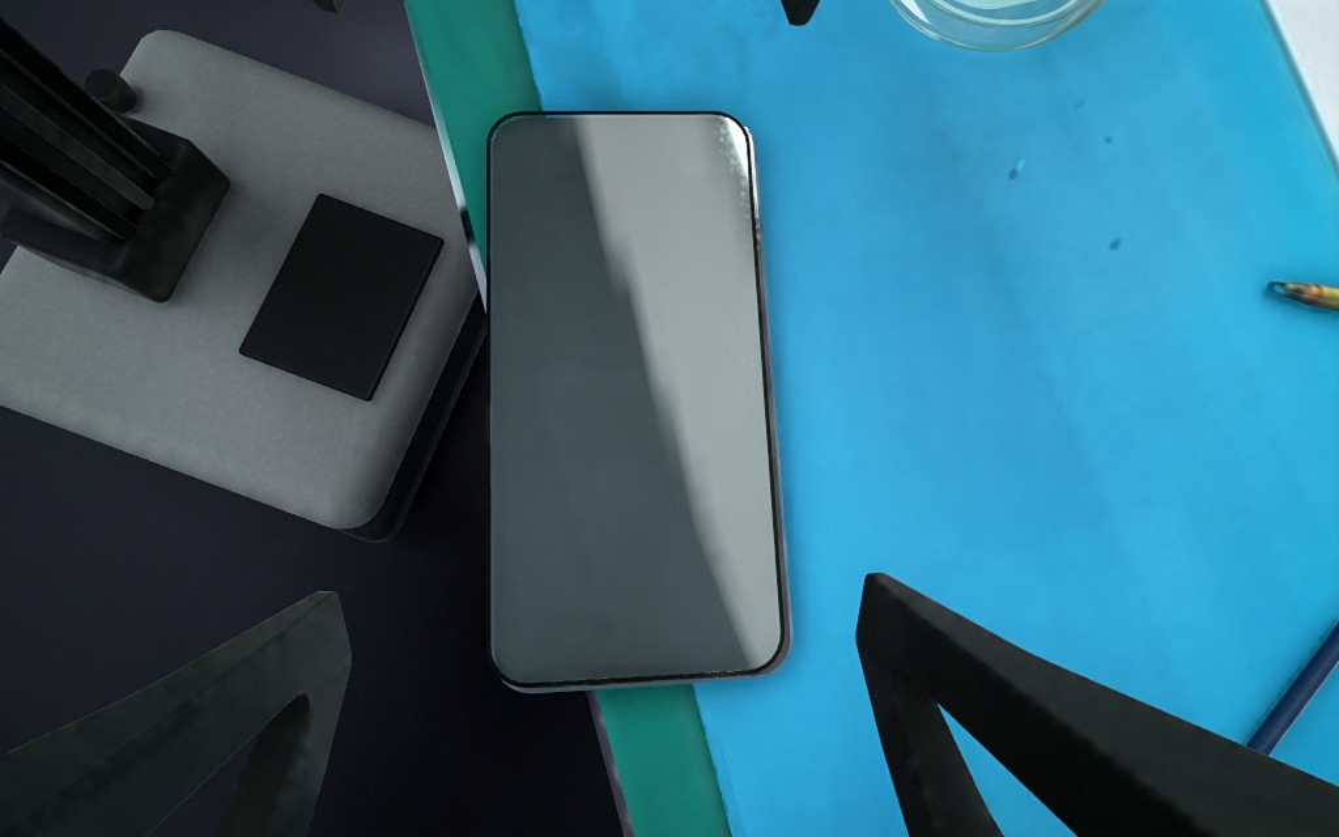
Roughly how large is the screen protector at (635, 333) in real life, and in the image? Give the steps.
Physical span ≈ 14.8 cm
Opposite edges: (635, 111), (635, 681)
Span in pixels = 681 − 111 = 570 px
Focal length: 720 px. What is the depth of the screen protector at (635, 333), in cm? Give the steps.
Depth = focal length × physical span / span in pixels = 720 × 14.8 / 570 = 18.7 cm
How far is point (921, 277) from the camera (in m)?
0.204
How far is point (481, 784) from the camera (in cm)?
89.3
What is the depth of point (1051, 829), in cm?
17.9
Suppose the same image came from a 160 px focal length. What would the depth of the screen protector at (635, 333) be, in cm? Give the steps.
Depth = focal length × physical span / span in pixels = 160 × 14.8 / 570 = 4.2 cm
